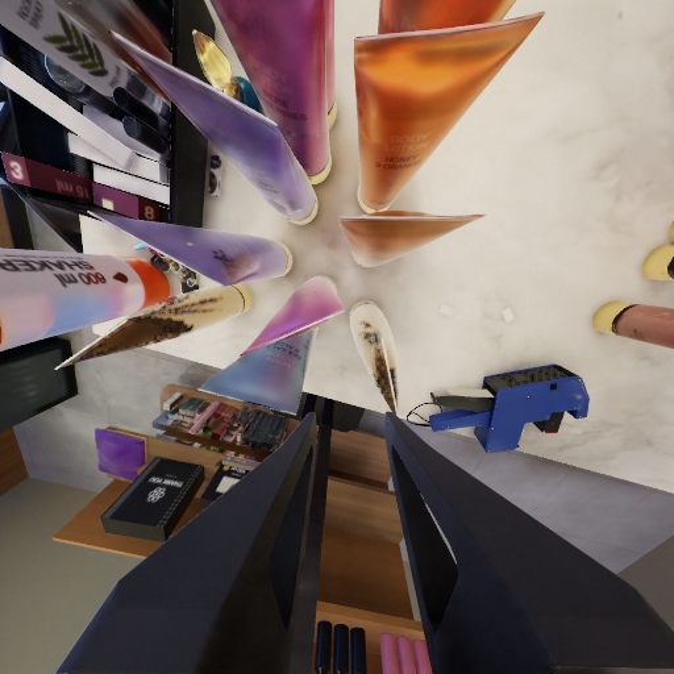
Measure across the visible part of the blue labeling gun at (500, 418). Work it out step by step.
Actual span ≈ 13.0 cm
Edges: (489, 375), (509, 450)
Span in the image = √((509 - 489)² + (450 - 375)²) = 78 px
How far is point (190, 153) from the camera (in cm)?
23.2
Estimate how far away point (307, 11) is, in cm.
9.1
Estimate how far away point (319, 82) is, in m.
0.124
